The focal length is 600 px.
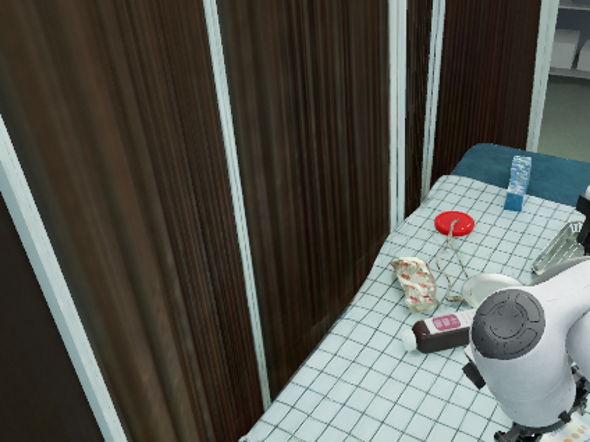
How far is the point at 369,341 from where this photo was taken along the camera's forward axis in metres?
1.093

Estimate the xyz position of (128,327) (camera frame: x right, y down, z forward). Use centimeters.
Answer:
(-17.7, 11.5, 65.8)

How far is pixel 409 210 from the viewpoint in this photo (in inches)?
63.72

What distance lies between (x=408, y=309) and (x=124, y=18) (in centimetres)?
76.4

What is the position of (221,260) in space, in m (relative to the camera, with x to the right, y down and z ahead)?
(-0.113, 0.063, 0.957)

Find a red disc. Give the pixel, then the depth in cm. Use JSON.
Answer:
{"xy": [455, 225], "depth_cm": 136.7}

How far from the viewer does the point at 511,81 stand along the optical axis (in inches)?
80.06

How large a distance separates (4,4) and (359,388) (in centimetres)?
76.1

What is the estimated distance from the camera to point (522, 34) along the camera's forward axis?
6.518 feet

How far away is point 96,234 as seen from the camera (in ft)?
1.942

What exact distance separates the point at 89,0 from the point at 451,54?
4.406ft

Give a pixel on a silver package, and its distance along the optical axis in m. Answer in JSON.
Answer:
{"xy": [416, 295], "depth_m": 1.138}

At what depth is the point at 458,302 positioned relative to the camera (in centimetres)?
115.5

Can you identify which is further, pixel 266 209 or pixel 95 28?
pixel 266 209

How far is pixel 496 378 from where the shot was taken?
0.544 meters

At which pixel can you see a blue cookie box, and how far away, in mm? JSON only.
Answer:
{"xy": [516, 177], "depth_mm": 1470}

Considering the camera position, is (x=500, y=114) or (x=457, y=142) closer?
(x=457, y=142)

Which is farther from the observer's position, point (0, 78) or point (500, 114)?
point (500, 114)

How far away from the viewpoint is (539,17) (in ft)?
6.644

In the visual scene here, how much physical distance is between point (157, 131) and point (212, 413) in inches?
17.95
